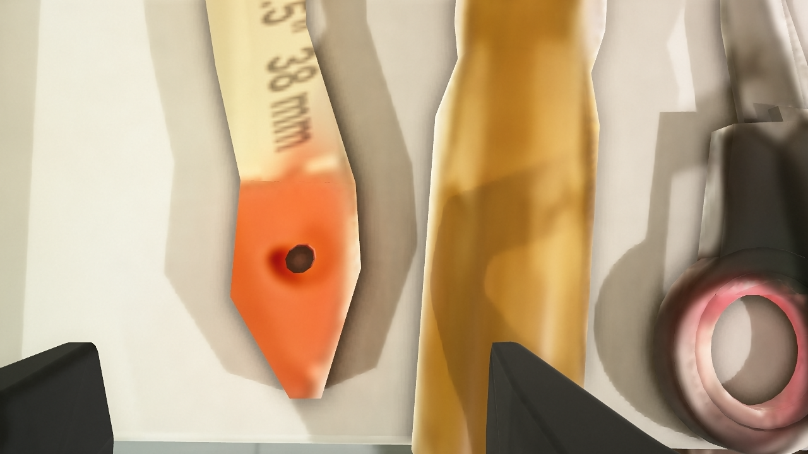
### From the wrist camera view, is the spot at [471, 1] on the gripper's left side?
no

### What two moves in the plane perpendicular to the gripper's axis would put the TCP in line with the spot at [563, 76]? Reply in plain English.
In the plane normal to the approach direction, the tool must move to align with the spot at [563, 76] by 3.7 cm right and 1.8 cm up.

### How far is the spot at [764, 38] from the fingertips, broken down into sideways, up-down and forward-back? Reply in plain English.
The arm brings its fingertips to the spot at [764, 38] by translating the gripper 8.0 cm right, 1.7 cm up and 9.0 cm forward.

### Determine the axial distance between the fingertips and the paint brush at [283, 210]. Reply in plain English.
The remaining forward travel before the fingers are even with the paint brush at [283, 210] is 5.6 cm.

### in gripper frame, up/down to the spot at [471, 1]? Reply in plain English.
In the gripper's frame, the spot at [471, 1] sits relative to its pointing line, up or down, at 2.8 cm up.

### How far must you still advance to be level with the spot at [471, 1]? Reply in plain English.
Counting only the direction the gripper points, the spot at [471, 1] is ahead of the jaw tips by 7.0 cm.

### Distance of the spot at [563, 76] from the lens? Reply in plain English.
The spot at [563, 76] lies at roughly 13.7 cm from the camera.

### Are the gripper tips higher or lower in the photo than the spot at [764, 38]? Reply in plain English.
In the photo, the gripper tips appear lower than the spot at [764, 38].

